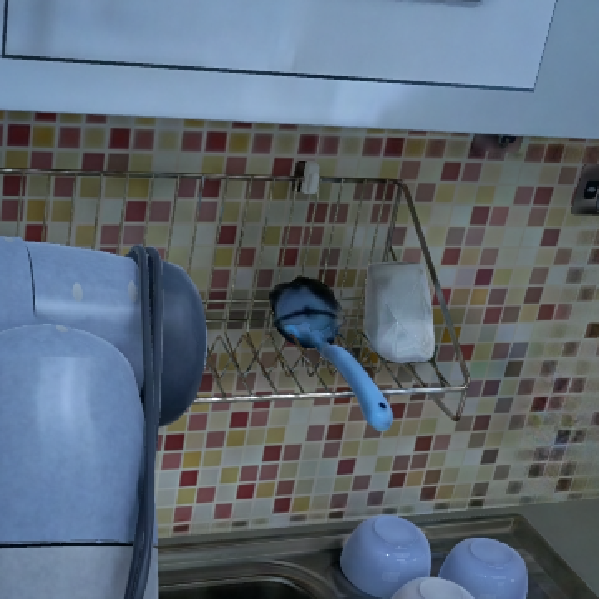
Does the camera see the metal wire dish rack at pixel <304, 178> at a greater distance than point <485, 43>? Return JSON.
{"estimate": true}
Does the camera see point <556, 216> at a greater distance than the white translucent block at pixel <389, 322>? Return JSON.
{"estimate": true}
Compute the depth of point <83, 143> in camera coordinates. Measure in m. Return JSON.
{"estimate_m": 1.23}
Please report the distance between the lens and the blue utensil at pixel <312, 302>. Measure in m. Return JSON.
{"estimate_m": 1.29}
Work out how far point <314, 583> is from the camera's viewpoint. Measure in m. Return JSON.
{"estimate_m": 1.46}
